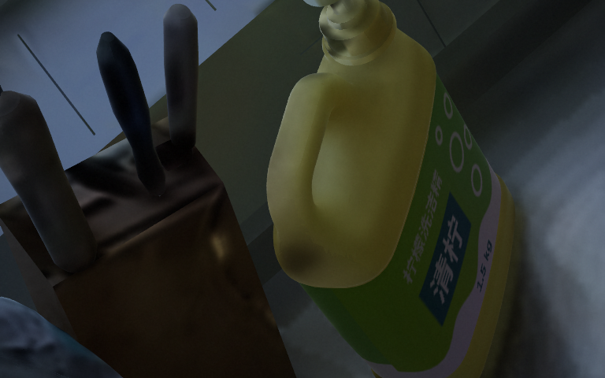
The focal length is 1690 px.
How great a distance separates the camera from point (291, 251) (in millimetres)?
849

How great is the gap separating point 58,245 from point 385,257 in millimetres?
166

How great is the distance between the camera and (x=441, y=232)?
0.921 meters

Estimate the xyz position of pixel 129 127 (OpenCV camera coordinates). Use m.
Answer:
(-0.086, -0.030, 0.843)

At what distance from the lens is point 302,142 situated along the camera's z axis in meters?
0.835

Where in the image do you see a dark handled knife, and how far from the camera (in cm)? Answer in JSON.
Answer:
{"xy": [131, 110], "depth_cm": 83.2}

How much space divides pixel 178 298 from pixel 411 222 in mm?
136

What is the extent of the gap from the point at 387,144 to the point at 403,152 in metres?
0.011

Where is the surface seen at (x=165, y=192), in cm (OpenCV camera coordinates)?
(-7.2, 0.2, 88.7)

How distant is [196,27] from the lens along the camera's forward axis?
0.833m

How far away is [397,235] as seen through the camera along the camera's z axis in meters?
0.872

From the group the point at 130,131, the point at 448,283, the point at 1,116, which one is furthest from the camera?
the point at 448,283

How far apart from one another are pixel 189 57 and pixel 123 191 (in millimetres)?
95

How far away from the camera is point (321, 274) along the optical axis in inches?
33.85

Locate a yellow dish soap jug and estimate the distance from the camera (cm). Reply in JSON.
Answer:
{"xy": [417, 257], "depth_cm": 89.6}

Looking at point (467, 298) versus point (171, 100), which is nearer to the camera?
point (171, 100)

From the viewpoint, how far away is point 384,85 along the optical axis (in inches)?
34.97

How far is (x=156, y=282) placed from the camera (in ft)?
2.963

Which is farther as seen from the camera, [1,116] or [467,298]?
[467,298]
